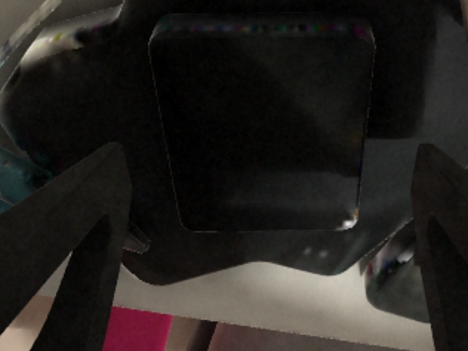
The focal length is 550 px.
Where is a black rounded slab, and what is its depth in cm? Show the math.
Location: (252, 117)
Edges: (161, 123), (367, 120)
Span in pixels = √((367 − 161)² + (123 − 120)²) = 206 px
Physical span ≈ 4.2 cm
Distance = focal length × physical span ÷ span in pixels = 550 × 4.2 ÷ 206 = 11.2 cm
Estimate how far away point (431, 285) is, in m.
0.104
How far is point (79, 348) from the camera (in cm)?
9.5
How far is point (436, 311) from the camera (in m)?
0.102
